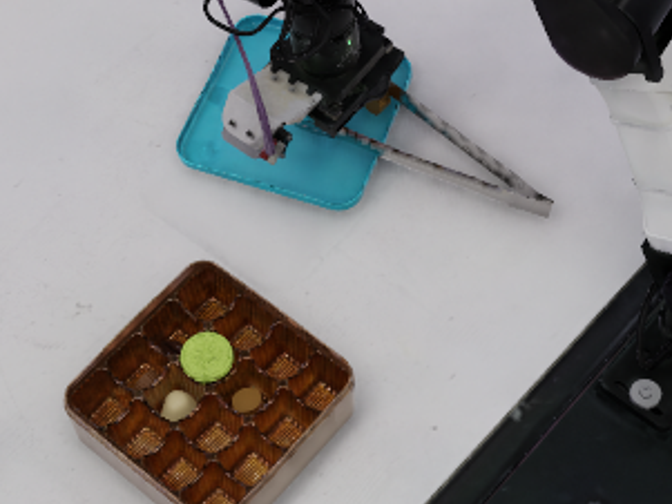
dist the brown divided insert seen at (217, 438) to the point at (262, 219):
0.22 m.
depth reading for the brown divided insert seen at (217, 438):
1.22 m.
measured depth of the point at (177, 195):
1.36 m.
